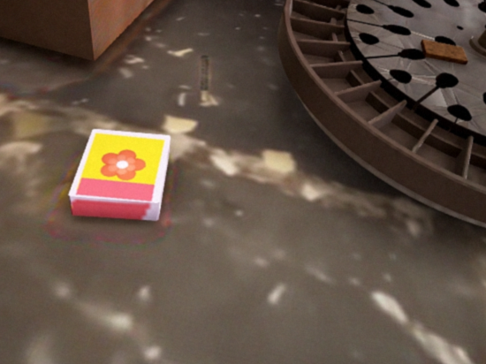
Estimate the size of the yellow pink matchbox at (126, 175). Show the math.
True span ≈ 2.9 cm
Edge pixels: (76, 171), (165, 179)
Span in the image = √((165 - 76)² + (179 - 171)²) = 89 px
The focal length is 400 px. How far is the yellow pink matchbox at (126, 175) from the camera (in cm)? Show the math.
Distance = focal length × true span / span in the image = 400 × 2.9 / 89 = 13.0 cm
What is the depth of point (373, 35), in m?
0.172
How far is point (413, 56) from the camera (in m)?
0.172
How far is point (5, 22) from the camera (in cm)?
18.8
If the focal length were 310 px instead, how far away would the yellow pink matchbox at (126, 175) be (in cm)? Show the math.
Distance = focal length × true span / span in the image = 310 × 2.9 / 89 = 10.1 cm
